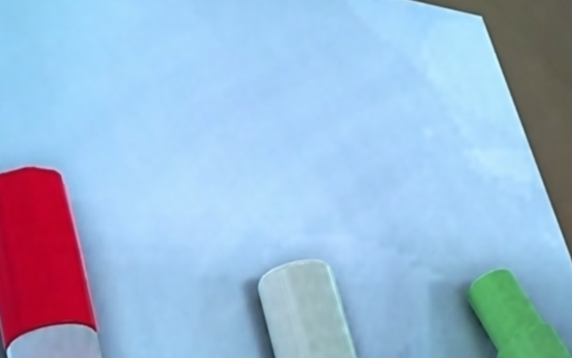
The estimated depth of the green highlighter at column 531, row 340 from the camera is 0.360 metres.
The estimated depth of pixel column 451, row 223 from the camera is 0.387 metres.
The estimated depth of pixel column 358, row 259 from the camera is 0.359 metres.
